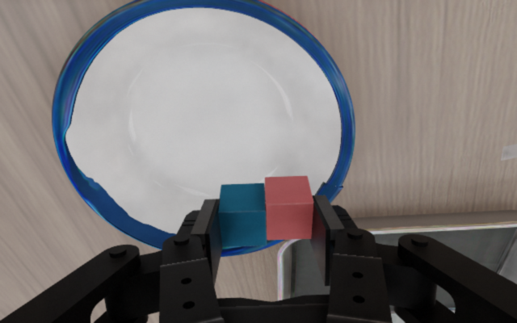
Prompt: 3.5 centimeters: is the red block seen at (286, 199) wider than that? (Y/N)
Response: N

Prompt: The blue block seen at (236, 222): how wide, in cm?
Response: 2.0 centimeters

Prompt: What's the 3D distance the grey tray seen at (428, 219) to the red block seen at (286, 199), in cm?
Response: 14.3 centimeters

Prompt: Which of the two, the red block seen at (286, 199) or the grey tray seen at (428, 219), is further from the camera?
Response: the grey tray

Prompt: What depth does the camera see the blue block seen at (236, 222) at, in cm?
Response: 14.6 centimeters

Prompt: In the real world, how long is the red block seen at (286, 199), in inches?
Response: 1.1 inches

